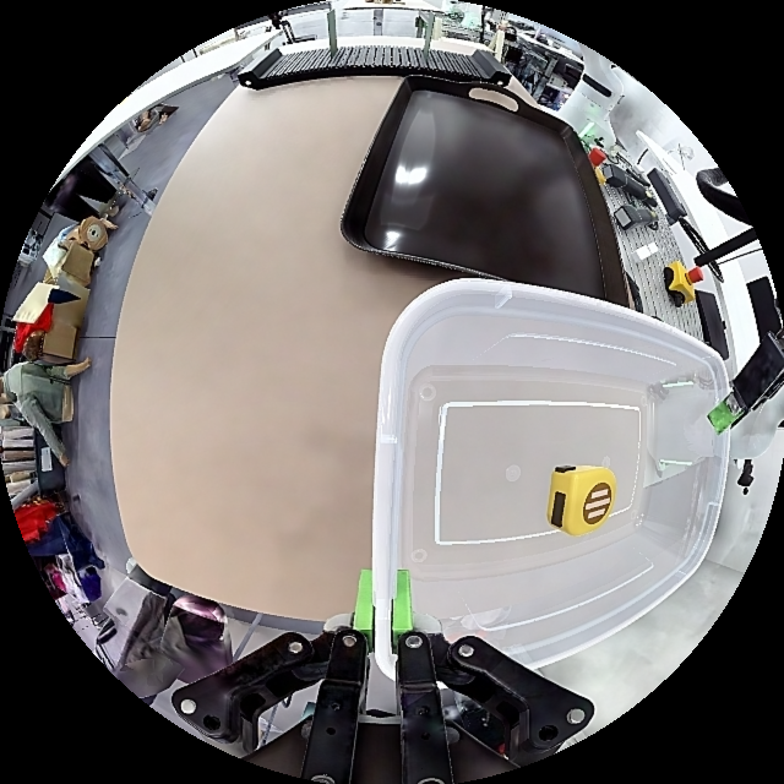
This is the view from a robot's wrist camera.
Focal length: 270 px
the depth at the tape measure at (582, 486)? Reply in plain English.
Answer:
Roughly 6.5 in.
For alignment with the dark serving tray at (555, 212), what lateral step should the arm take? Reply in plain English.
Answer:
Around 7.3 in to the right.
To get the tool pointing straight at the tape measure at (582, 486), which way do I go and by how much? Reply in plain English.
Answer:
Slide 5.9 in to the right and 0.6 in up.
how far forward along the gripper's axis is the dark serving tray at (555, 212) relative to the finger tips
Reply in plain English.
Answer:
The dark serving tray at (555, 212): 5.8 in.
